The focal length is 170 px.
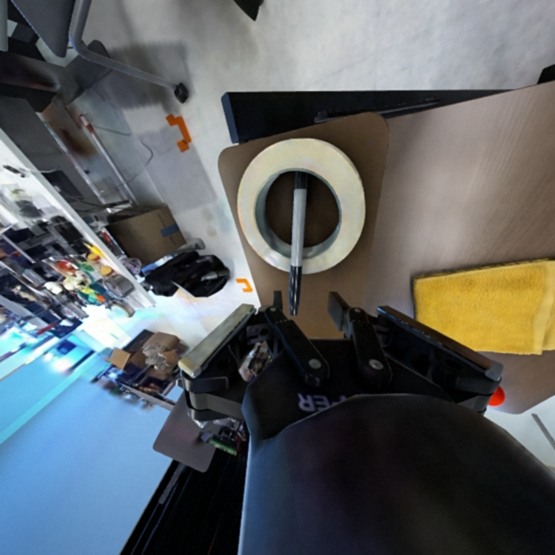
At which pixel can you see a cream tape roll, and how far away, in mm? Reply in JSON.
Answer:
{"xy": [349, 205], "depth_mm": 130}

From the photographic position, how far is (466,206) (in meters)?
0.23

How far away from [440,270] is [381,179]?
24.5cm

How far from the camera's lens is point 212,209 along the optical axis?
1179 mm

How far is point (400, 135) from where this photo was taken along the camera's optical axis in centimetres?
20.6

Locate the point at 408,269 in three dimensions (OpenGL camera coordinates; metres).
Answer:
(0.225, 0.014, -0.297)

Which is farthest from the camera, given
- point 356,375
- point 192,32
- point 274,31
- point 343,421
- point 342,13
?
point 192,32

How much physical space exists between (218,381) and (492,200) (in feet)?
1.16

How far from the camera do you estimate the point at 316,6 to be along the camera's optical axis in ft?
1.91

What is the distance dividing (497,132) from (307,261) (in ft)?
0.81

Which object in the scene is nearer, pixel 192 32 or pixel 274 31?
pixel 274 31

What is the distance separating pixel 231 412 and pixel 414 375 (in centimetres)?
8.0

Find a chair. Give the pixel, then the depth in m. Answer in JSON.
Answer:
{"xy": [62, 14], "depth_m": 0.428}

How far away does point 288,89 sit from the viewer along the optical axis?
2.361 ft

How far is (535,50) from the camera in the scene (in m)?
0.51

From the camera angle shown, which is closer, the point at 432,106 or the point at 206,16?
the point at 432,106

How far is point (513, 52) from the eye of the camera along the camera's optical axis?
518 mm

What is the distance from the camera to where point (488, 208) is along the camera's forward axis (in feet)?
0.72

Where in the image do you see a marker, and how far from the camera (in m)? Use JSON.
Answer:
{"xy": [299, 238], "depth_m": 0.157}

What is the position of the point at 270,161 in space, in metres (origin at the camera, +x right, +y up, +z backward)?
(-0.006, 0.088, -0.130)
